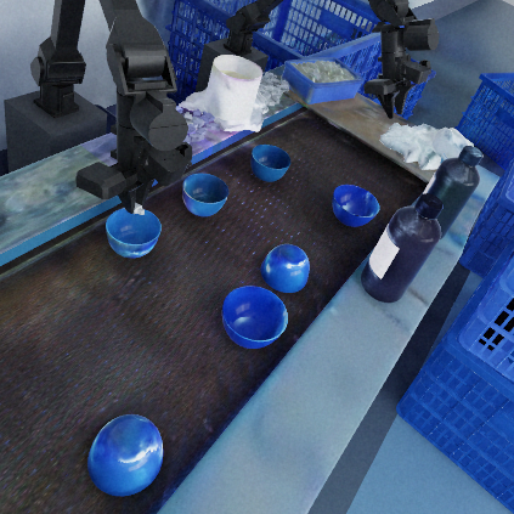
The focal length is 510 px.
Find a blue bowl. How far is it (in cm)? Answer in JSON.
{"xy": [134, 235], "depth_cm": 89.3}
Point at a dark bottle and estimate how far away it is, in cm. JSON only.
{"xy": [385, 286], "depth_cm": 88.4}
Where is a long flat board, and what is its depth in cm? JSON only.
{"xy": [357, 118], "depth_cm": 139.9}
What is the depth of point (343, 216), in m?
1.048
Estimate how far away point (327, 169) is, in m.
1.239
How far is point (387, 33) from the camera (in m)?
1.172
